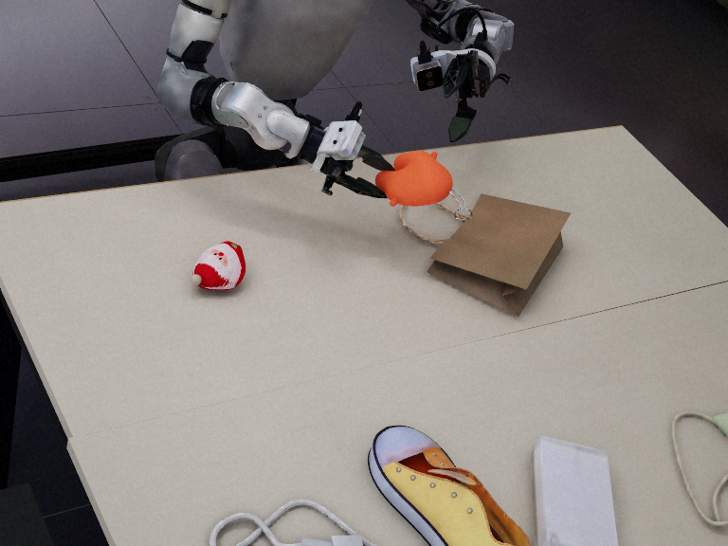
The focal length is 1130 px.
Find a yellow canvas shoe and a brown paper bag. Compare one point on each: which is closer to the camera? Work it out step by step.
Yellow canvas shoe: pixel (450, 516), depth ≈ 123.9 cm
Brown paper bag: pixel (505, 278), depth ≈ 158.7 cm
Depths: 123.9 < 158.7
Answer: yellow canvas shoe
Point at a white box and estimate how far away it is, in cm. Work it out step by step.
Position in the image: (559, 503)
Edge pixels: (531, 492), (611, 488)
Apparent size = √((611 − 531)² + (492 − 488)²) = 80 px
Real size ≈ 9.5 cm
Distance = focal length × real size / apparent size = 1130 × 9.5 / 80 = 134.2 cm
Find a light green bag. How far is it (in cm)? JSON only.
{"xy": [723, 418], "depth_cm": 153.7}
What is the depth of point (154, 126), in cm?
303.4
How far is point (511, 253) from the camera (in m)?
1.636
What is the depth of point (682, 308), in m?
1.727
